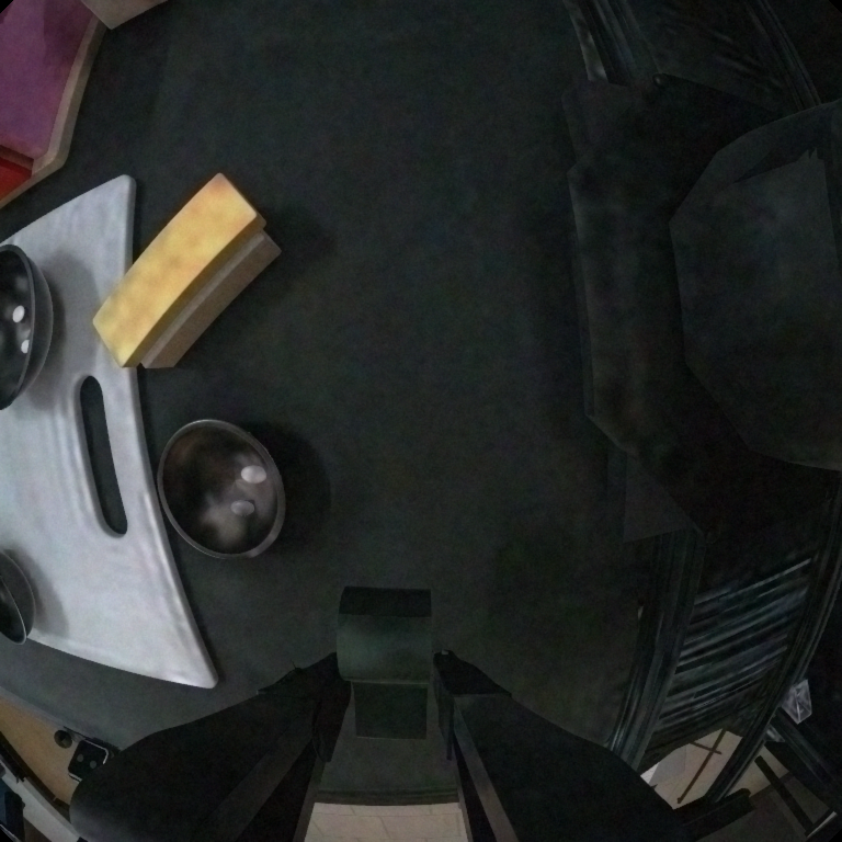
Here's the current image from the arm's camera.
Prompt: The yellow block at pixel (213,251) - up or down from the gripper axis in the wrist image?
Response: Up

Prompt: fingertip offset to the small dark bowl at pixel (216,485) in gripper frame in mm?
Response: Left by 81 mm, then up by 28 mm, then forward by 68 mm

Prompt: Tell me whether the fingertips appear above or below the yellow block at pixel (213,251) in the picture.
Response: Below

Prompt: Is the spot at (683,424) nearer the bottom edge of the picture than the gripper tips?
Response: No

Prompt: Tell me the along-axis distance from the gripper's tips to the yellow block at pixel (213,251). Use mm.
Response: Roughly 39 mm

